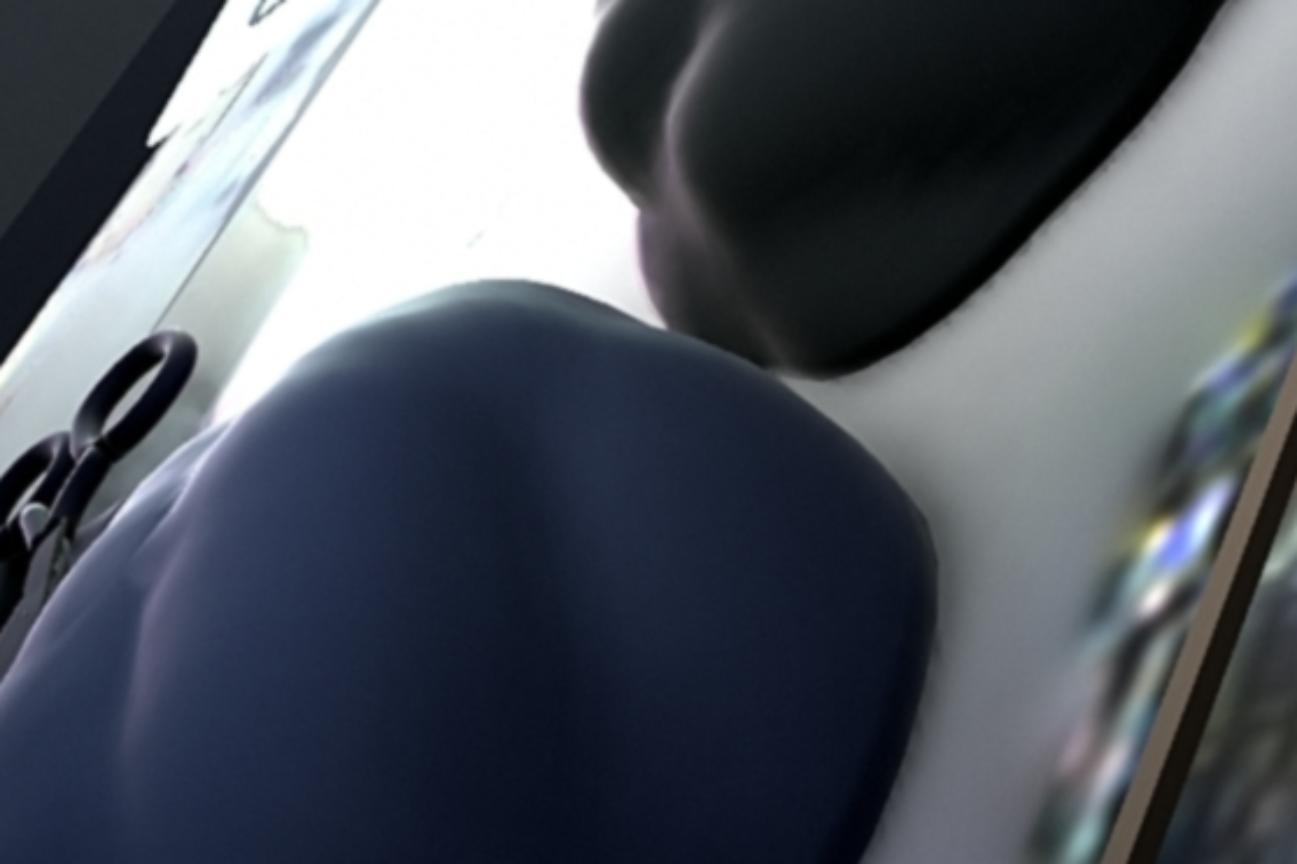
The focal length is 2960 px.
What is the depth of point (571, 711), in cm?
33.9
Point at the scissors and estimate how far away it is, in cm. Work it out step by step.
Position in the image: (59, 494)
Endpoints: (12, 558), (153, 333)
Apparent span = √((153 - 12)² + (558 - 333)²) = 266 px
True span ≈ 6.4 cm
Depth = focal length × true span / apparent span = 2960 × 6.4 / 266 = 71.2 cm
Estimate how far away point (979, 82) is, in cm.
42.0
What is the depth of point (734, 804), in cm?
34.1
